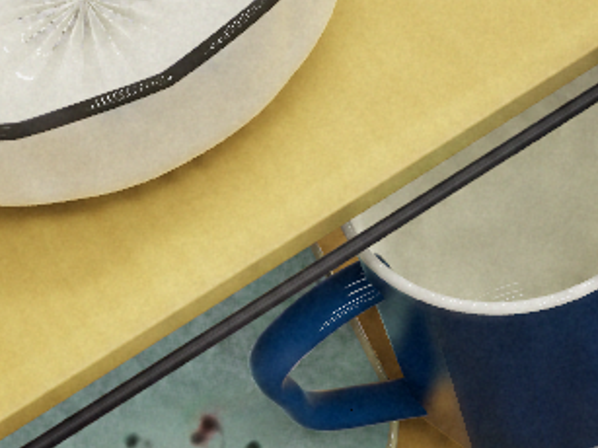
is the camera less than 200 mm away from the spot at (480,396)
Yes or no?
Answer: no
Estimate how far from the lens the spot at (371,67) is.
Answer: 361 mm
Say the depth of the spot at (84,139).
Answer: 312 mm
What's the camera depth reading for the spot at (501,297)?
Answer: 488 mm
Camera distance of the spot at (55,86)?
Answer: 367 mm
